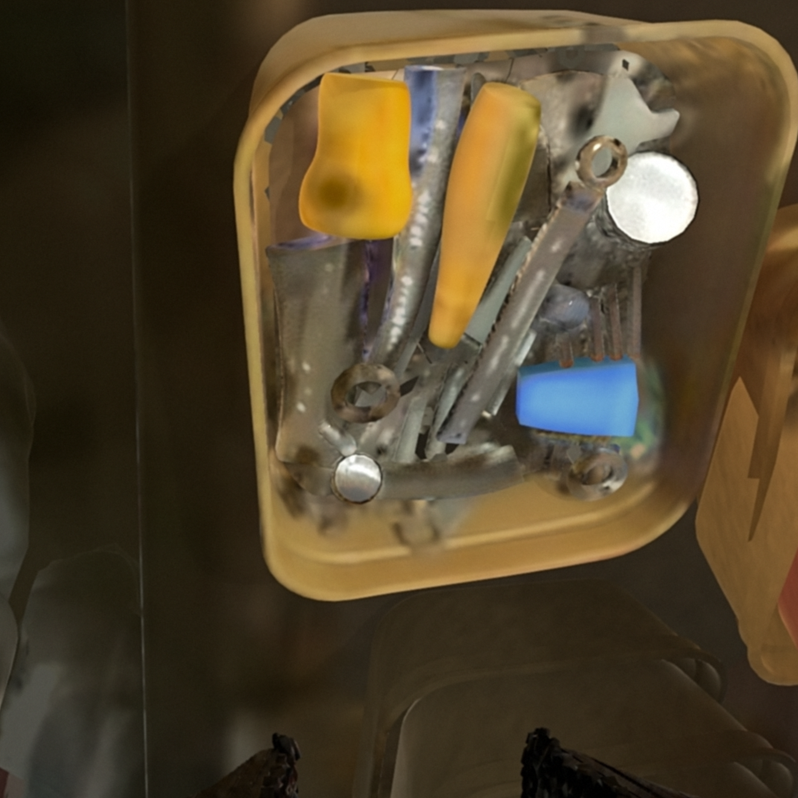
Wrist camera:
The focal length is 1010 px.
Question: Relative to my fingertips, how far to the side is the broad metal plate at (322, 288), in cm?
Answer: 1.3 cm left

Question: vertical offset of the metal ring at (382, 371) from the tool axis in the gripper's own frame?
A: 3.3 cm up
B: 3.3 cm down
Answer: A

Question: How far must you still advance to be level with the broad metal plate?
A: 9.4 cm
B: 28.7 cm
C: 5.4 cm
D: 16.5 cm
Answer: D

